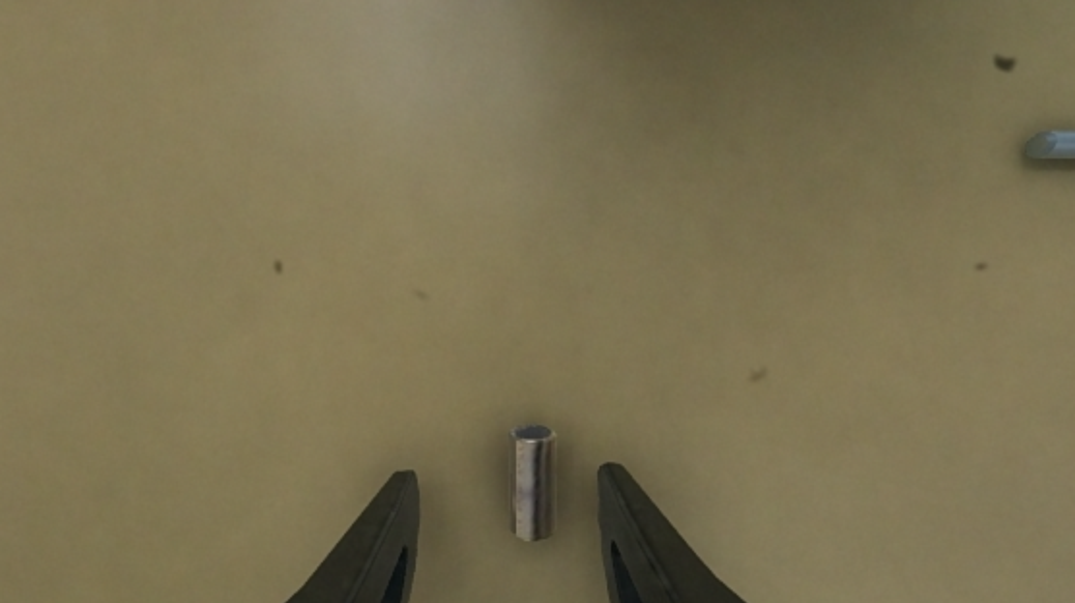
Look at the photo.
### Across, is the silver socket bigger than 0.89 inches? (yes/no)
No

